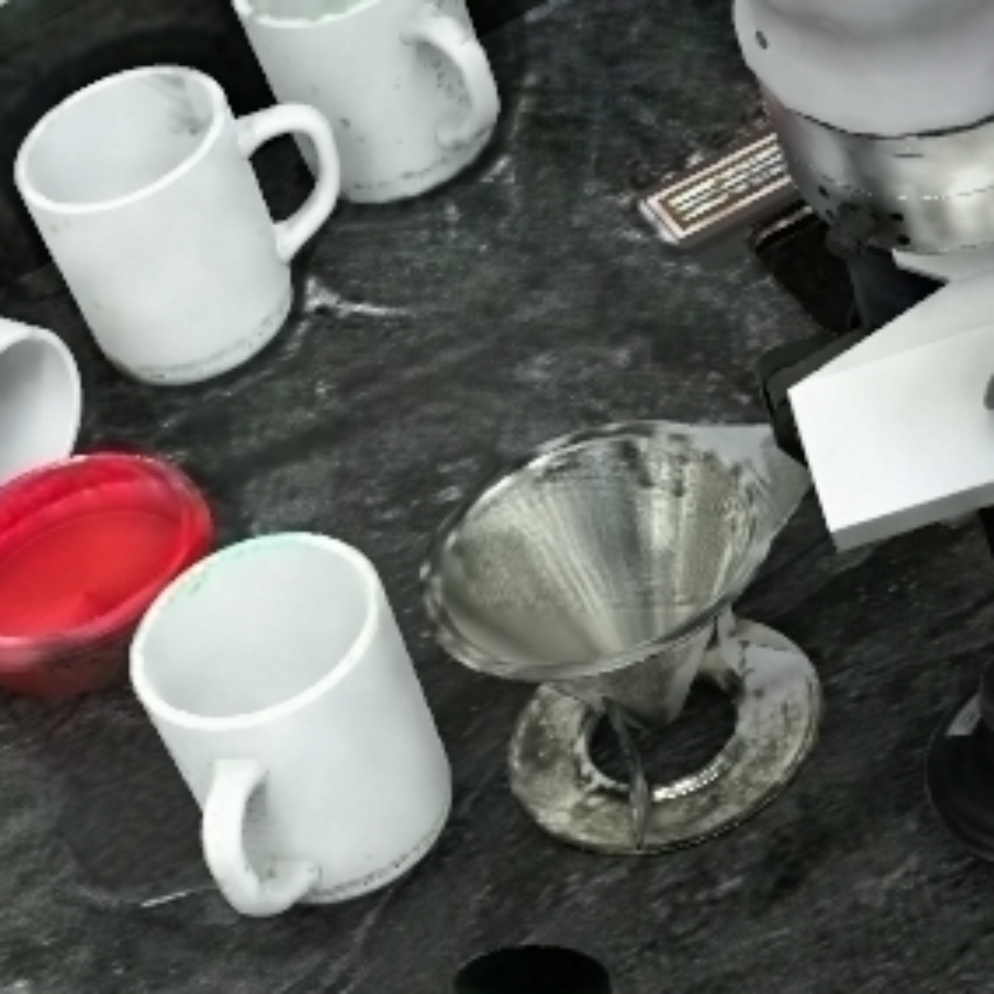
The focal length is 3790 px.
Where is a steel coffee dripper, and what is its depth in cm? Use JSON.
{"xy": [656, 568], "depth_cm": 116.4}
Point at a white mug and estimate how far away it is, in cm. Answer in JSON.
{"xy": [260, 666], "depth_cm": 119.8}
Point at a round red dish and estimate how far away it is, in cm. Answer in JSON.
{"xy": [12, 607], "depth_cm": 132.3}
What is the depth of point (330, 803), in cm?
114.1
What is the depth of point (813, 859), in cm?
112.3
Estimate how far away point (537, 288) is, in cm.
135.5
